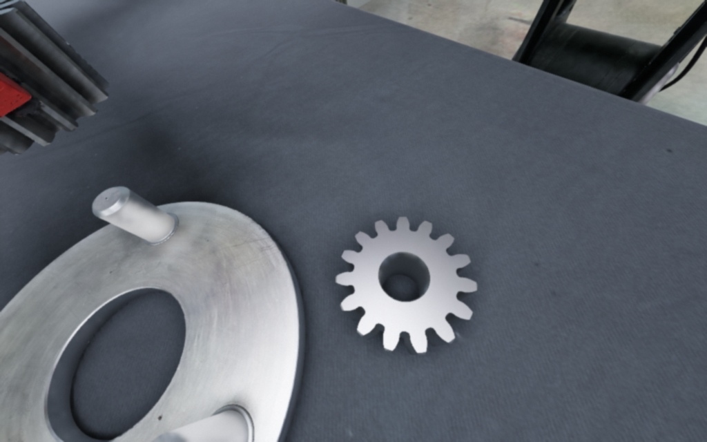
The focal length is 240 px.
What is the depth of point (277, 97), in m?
0.170
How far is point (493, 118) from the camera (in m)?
0.135
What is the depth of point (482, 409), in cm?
7.5
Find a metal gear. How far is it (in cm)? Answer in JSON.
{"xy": [433, 299], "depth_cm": 6.9}
